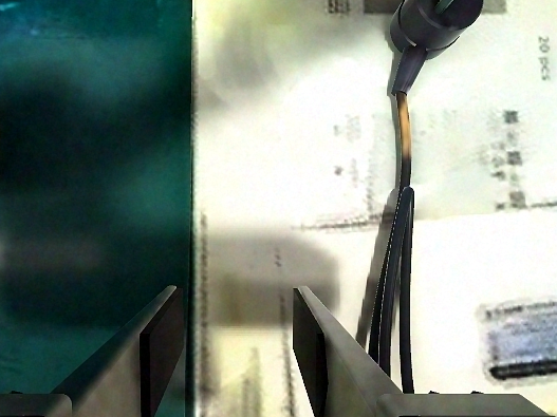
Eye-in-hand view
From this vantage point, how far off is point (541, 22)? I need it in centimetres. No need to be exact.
About 22 centimetres
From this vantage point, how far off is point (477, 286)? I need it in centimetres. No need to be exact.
About 20 centimetres
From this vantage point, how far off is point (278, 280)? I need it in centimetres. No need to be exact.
About 18 centimetres
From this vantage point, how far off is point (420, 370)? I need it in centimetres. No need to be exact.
About 19 centimetres
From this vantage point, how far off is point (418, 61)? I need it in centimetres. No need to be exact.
About 19 centimetres
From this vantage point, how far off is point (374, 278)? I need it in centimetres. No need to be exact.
About 19 centimetres
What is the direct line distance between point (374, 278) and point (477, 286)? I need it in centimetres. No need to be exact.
About 6 centimetres
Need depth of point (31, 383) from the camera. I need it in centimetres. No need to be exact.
About 16 centimetres
